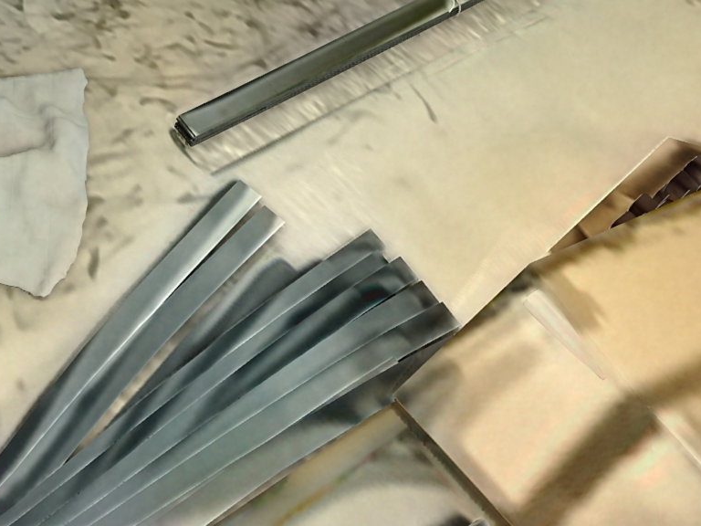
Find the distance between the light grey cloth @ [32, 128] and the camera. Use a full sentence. The distance from the camera to the light grey cloth @ [32, 128] is 3.02m.
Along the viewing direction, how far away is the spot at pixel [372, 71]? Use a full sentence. The distance from the camera to the spot at pixel [372, 71] is 3.23m.
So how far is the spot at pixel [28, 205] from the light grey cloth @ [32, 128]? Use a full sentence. The spot at pixel [28, 205] and the light grey cloth @ [32, 128] are 0.11m apart.
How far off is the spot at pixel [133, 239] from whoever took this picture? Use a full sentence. Seen from the camera, the spot at pixel [133, 239] lies at a depth of 2.99m.
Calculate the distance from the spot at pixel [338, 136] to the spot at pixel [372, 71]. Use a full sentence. From the spot at pixel [338, 136] to the spot at pixel [372, 71] it is 0.12m.
